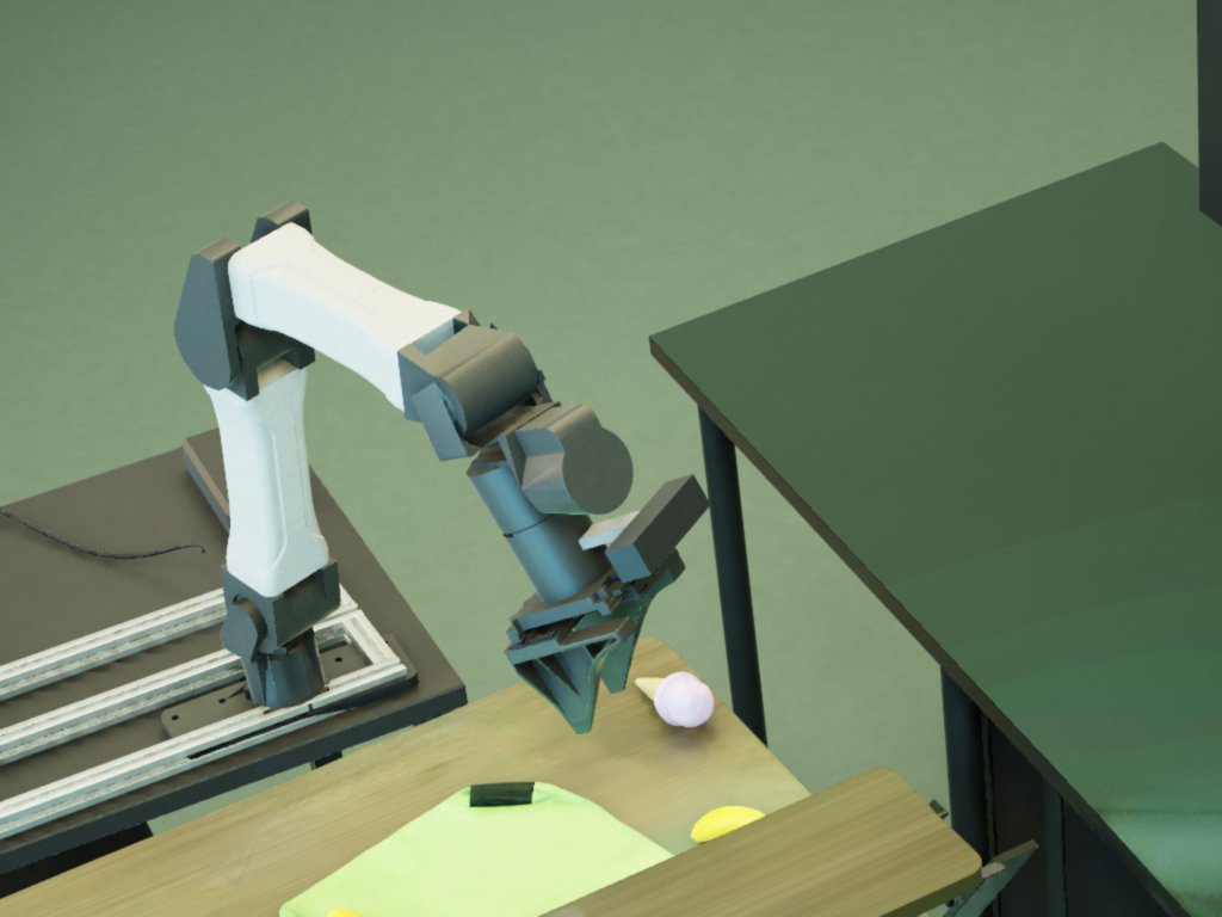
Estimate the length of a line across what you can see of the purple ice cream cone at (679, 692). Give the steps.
True span ~ 4.0 cm
Edges: (657, 710), (697, 679)
Apparent span = sqrt((697 - 657)**2 + (710 - 679)**2) = 51 px
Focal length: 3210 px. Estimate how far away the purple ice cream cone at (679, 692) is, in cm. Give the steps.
Distance = focal length * true span / apparent span = 3210 * 4.0 / 51 = 251.8 cm
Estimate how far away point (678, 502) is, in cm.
213.4
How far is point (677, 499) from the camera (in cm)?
213.4
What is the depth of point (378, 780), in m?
2.423
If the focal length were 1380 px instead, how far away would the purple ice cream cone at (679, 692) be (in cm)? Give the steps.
Distance = focal length * true span / apparent span = 1380 * 4.0 / 51 = 108.2 cm
